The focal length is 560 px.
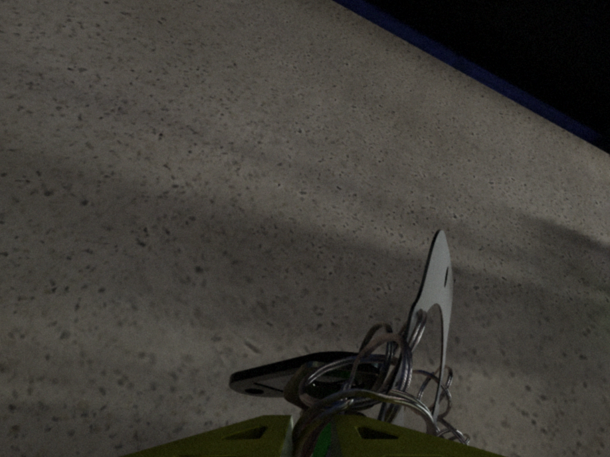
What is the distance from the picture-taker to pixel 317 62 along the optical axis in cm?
48.0

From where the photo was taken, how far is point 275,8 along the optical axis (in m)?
0.52

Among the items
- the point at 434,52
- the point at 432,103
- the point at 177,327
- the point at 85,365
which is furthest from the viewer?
the point at 434,52

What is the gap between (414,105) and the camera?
49.3cm

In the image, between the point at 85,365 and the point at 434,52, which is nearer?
the point at 85,365

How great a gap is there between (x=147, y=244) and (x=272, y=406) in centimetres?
10.3

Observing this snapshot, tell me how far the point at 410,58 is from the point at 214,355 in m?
0.40

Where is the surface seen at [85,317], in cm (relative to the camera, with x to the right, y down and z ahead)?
(-9.6, 3.9, 24.9)

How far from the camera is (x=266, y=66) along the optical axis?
445 millimetres

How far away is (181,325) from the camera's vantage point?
0.864 feet

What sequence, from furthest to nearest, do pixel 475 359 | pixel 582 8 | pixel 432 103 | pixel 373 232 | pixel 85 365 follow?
pixel 582 8 → pixel 432 103 → pixel 373 232 → pixel 475 359 → pixel 85 365

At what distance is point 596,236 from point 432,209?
0.531ft

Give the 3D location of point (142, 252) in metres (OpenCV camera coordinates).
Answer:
(-0.081, 0.012, 0.283)

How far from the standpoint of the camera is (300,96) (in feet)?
1.42

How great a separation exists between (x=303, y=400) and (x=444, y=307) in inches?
3.75

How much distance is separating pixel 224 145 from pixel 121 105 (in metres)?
0.07

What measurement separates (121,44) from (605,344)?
1.263 ft

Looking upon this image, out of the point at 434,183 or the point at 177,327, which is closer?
the point at 177,327

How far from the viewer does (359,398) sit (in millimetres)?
111

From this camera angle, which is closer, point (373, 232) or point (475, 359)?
point (475, 359)

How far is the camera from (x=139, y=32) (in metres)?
0.41

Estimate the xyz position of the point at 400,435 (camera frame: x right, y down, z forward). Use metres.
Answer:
(0.014, 0.030, 0.080)

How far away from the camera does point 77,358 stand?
0.771 feet
